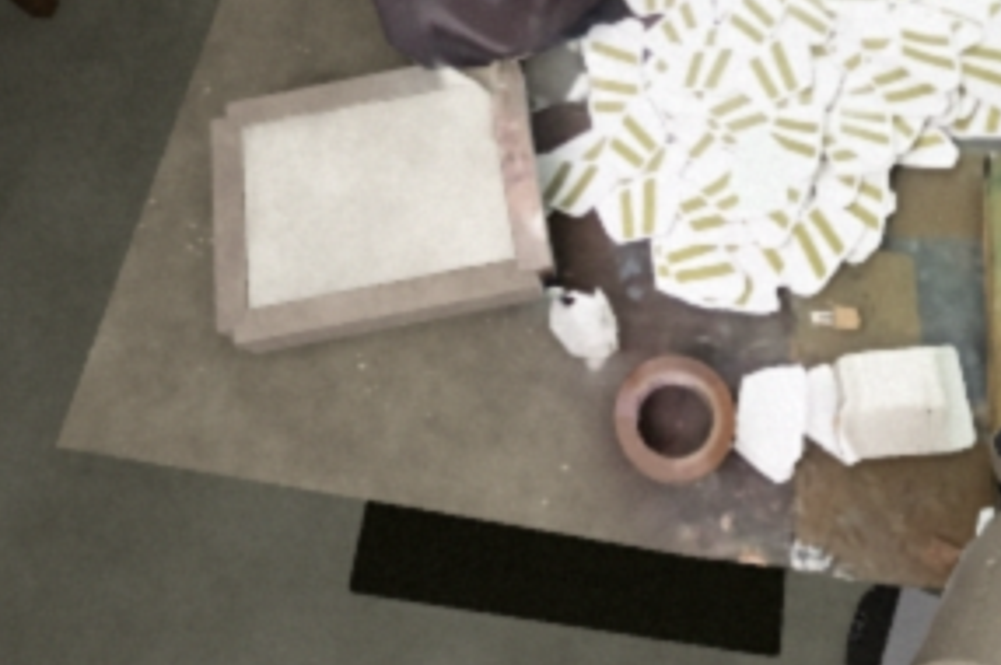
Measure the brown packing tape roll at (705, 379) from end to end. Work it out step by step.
True size ≈ 12.2 cm
Edges: (673, 354), (673, 482)
Apparent size = 482 - 354 = 128 px
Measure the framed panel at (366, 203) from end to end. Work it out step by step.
True size ≈ 36.0 cm
Edges: (214, 232), (538, 171)
Apparent size = √((538 - 214)² + (232 - 171)²) = 330 px
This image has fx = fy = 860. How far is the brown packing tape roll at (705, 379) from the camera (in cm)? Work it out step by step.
Distance = focal length · true size / apparent size = 860 · 12.2 / 128 = 82.0 cm
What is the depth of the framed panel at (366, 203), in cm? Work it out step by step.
Distance = focal length · true size / apparent size = 860 · 36.0 / 330 = 93.8 cm
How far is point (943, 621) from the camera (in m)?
0.510
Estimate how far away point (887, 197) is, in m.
0.927
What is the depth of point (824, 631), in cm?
155.6
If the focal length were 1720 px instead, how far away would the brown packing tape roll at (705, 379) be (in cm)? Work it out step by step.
Distance = focal length · true size / apparent size = 1720 · 12.2 / 128 = 163.9 cm
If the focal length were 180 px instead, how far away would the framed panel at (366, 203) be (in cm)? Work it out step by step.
Distance = focal length · true size / apparent size = 180 · 36.0 / 330 = 19.6 cm
